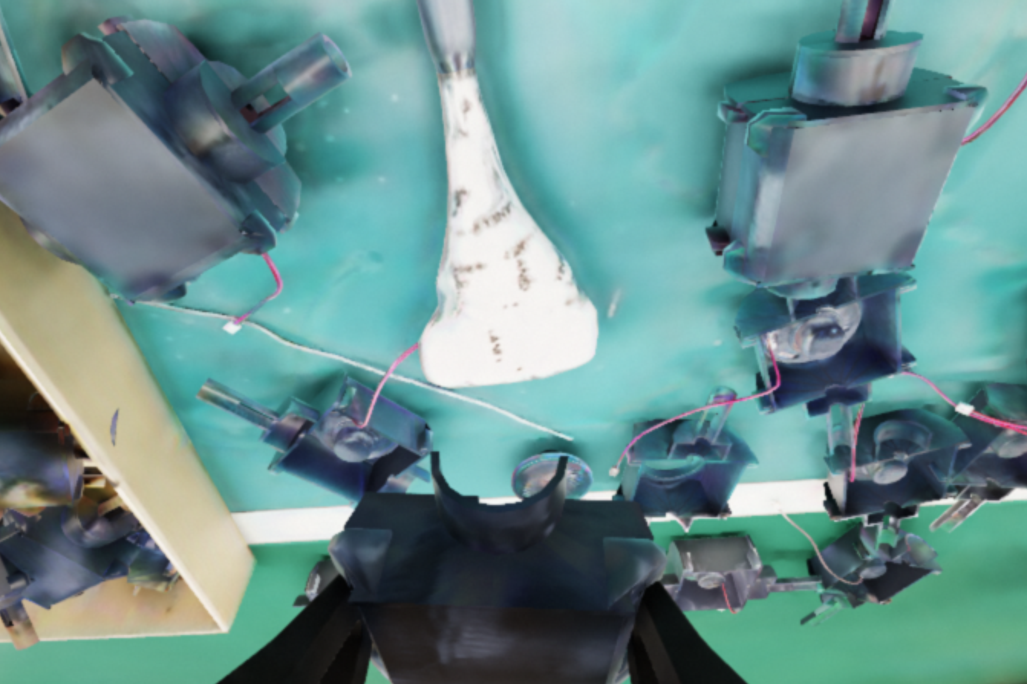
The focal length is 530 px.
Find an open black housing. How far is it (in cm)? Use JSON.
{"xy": [822, 372], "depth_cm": 26.6}
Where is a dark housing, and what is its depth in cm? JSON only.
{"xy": [80, 172], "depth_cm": 15.2}
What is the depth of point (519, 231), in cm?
20.4
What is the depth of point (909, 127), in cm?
15.3
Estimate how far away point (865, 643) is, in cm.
53.7
